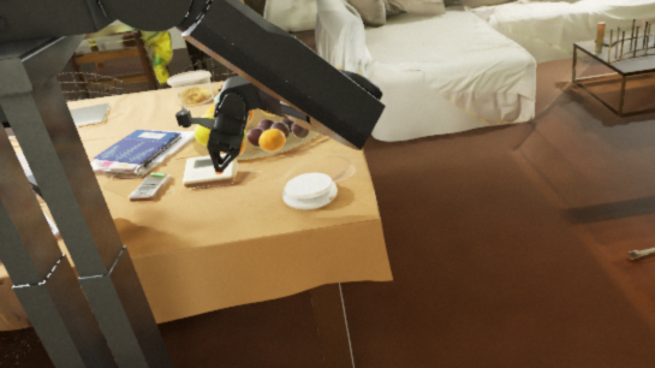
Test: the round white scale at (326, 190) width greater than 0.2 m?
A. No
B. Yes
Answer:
A.
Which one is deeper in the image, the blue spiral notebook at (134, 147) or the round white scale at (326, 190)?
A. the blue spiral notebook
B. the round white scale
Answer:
A.
